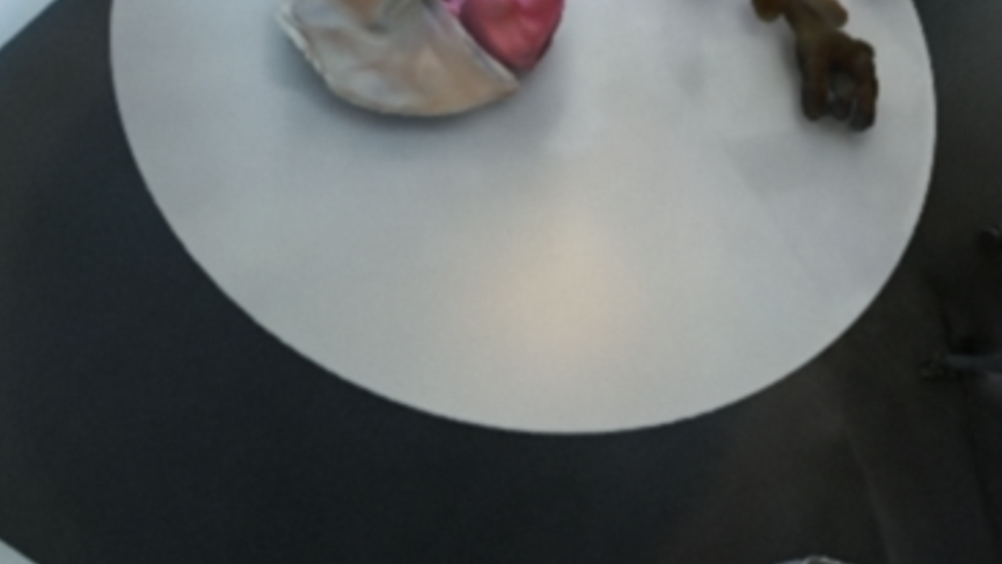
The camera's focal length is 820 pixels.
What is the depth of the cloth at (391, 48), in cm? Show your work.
Physical span ≈ 15.7 cm
Edges: (340, 96), (443, 0)
Span in the image = sqrt((443 - 340)^2 + (96 - 0)^2) = 141 px
Depth = focal length * physical span / span in the image = 820 * 15.7 / 141 = 91.3 cm
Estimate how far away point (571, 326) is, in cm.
86.1
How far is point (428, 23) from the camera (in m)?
0.89
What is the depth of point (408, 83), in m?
0.90
